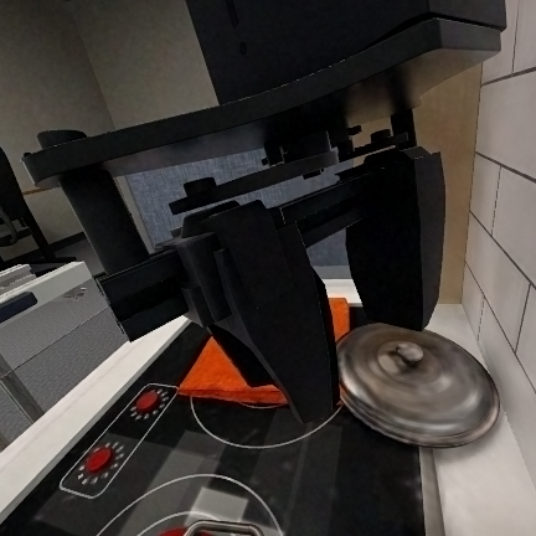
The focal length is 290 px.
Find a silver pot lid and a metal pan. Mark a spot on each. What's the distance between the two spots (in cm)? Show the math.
Silver pot lid: at (436, 413), depth ≈ 13.7 cm
Metal pan: at (246, 527), depth ≈ 8.9 cm
Gap in the image plane ≈ 8.4 cm
Depth gap = 13.7 - 8.9 = 4.8 cm
Straight-line distance = √(gap in the image plane² + depth gap²) = √(8.4² + 4.8²) = 9.7 cm
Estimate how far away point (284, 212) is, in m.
0.06
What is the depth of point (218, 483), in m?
0.13
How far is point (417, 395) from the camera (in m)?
0.15
